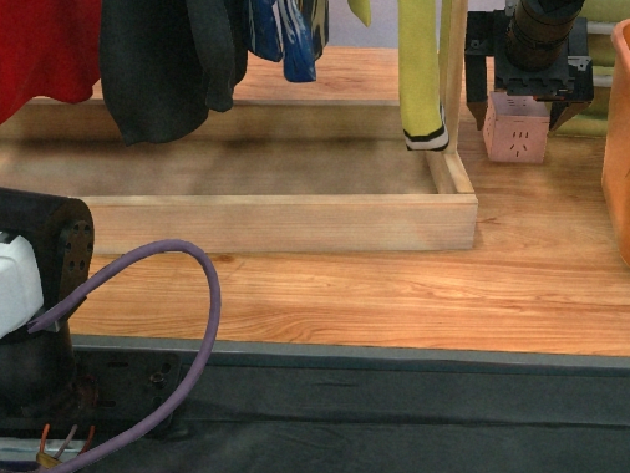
> Is the point at <537, 318> more in the foreground than the point at <365, 178>? Reply YES or NO.
YES
> Next, the distance between the yellow garment near <425, 103> and the blue patterned garment near <305, 42>.
roughly 4.5 in
> Report the depth value at the blue patterned garment near <305, 42>.
roughly 26.3 in
> Determine the distance from the point at <365, 178> to the point at <16, 458>.
roughly 17.9 in
> Checking: how far is the point at <537, 318> from the point at <369, 121>?
roughly 13.6 in
